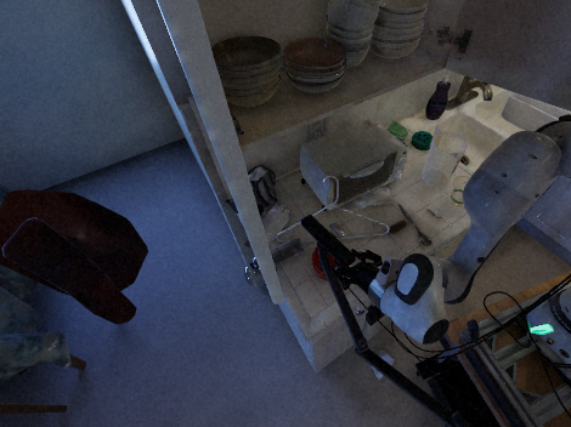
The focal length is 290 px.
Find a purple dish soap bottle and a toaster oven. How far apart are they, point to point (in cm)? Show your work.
Purple dish soap bottle: pixel (433, 108), depth ≈ 147.0 cm
Toaster oven: pixel (346, 152), depth ≈ 109.5 cm
Gap across the image ≈ 54.7 cm
Depth gap = 147.0 - 109.5 = 37.5 cm
Straight-line distance = √(gap across the image² + depth gap²) = √(54.7² + 37.5²) = 66.3 cm
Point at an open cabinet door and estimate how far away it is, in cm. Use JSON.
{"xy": [185, 27], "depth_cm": 15.2}
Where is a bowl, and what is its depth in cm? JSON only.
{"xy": [250, 101], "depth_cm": 73.9}
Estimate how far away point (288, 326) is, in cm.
172.1
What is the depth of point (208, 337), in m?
1.695
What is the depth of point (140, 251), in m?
1.680
